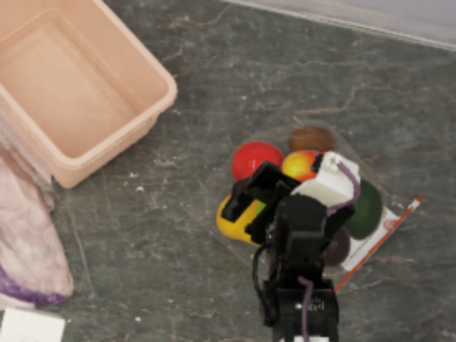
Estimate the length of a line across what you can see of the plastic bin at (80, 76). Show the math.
Real size ≈ 22.8 cm
Opposite edges: (3, 118), (118, 19)
Apparent size = sqrt((118 - 3)^2 + (118 - 19)^2) = 152 px
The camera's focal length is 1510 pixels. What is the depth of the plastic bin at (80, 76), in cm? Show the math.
Depth = focal length * real size / apparent size = 1510 * 22.8 / 152 = 226.5 cm
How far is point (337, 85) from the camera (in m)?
2.38
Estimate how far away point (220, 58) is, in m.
2.39
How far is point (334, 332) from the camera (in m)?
1.72
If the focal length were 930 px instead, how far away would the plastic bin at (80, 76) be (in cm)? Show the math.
Depth = focal length * real size / apparent size = 930 * 22.8 / 152 = 139.5 cm
